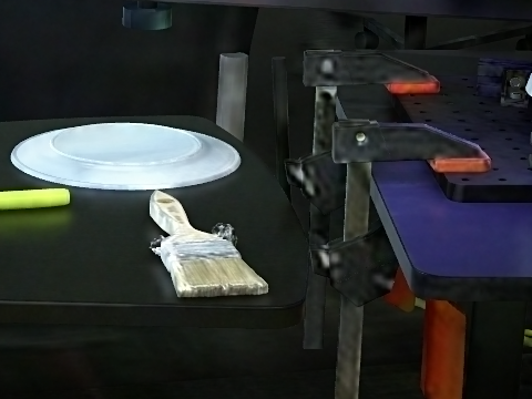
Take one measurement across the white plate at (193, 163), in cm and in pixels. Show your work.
Actual size ≈ 19.0 cm
Edges: (11, 156), (239, 156)
Apparent size = 239 - 11 = 228 px
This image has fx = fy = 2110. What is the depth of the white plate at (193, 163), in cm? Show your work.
Depth = focal length * actual size / apparent size = 2110 * 19.0 / 228 = 175.8 cm
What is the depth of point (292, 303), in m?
1.426
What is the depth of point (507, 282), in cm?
128.3
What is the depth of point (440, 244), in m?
1.341
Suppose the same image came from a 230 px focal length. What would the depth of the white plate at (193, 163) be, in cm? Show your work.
Depth = focal length * actual size / apparent size = 230 * 19.0 / 228 = 19.2 cm
